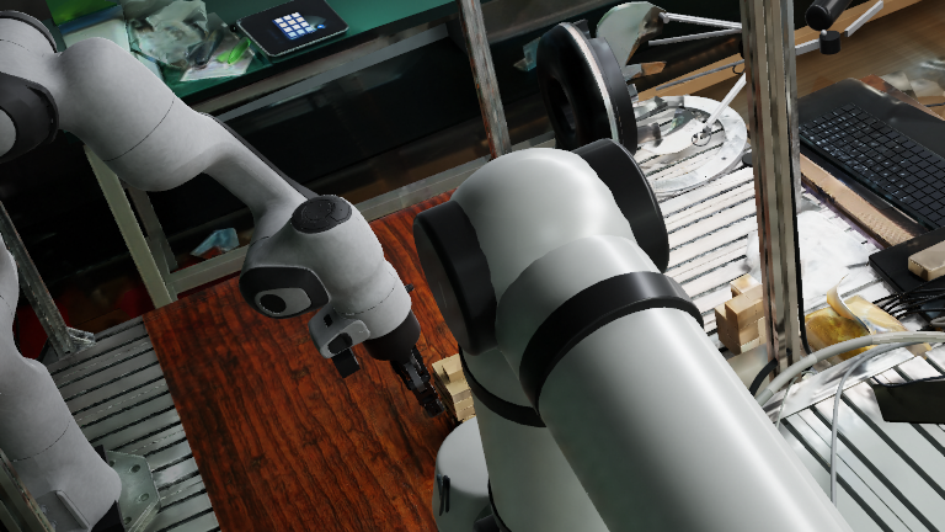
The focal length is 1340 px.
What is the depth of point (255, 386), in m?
1.99
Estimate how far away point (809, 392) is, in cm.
164.0
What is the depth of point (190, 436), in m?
1.93
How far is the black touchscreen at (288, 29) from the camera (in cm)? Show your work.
True size ≈ 19.4 cm
Edge pixels: (251, 43), (336, 13)
Size in the image = sqrt((336 - 251)^2 + (43 - 13)^2) = 90 px
Distance = focal length * true size / size in the image = 1340 * 19.4 / 90 = 288.8 cm
